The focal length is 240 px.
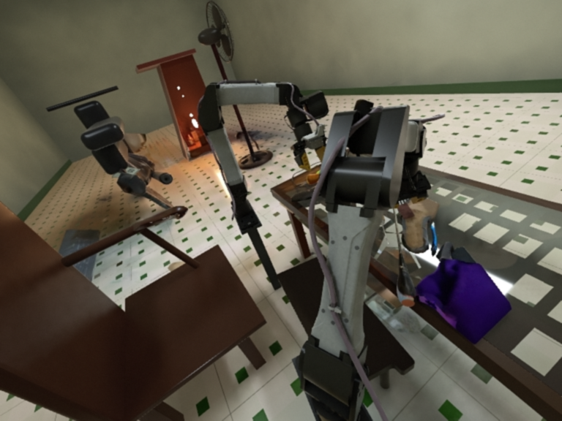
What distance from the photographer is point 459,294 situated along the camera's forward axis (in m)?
0.455

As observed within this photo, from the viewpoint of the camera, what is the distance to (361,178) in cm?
28.5

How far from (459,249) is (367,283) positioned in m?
0.225

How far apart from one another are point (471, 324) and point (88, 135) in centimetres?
200.7

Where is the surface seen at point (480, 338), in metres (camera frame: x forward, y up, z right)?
(0.410, -0.220, 0.344)

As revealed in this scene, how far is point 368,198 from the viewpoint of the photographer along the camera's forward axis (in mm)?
280

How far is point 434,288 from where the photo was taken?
0.478 metres

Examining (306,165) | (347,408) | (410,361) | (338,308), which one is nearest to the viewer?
(338,308)

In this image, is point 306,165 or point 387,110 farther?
point 306,165

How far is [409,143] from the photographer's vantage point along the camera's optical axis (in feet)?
1.377

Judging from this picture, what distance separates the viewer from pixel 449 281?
48.6 centimetres

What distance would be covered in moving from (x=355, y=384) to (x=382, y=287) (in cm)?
35.0

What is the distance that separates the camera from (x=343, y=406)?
0.323 m

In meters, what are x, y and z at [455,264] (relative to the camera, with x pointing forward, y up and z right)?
(0.506, -0.116, 0.372)

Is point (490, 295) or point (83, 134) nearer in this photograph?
point (490, 295)

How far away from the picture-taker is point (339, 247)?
0.997 ft

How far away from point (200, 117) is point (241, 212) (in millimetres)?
359
